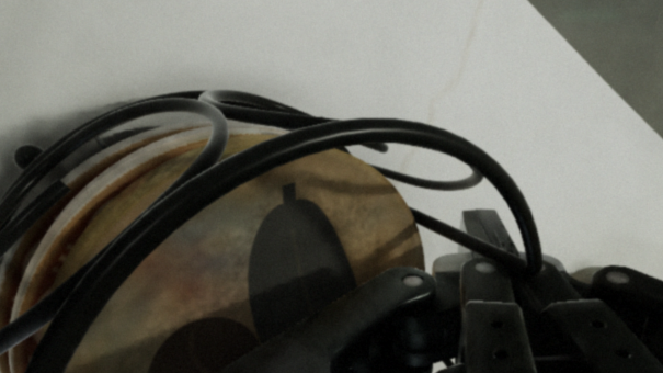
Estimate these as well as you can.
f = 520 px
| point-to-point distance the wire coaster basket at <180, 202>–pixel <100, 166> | 6.5 cm. |
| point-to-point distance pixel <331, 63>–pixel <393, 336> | 8.5 cm. |
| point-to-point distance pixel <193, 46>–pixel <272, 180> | 4.6 cm. |
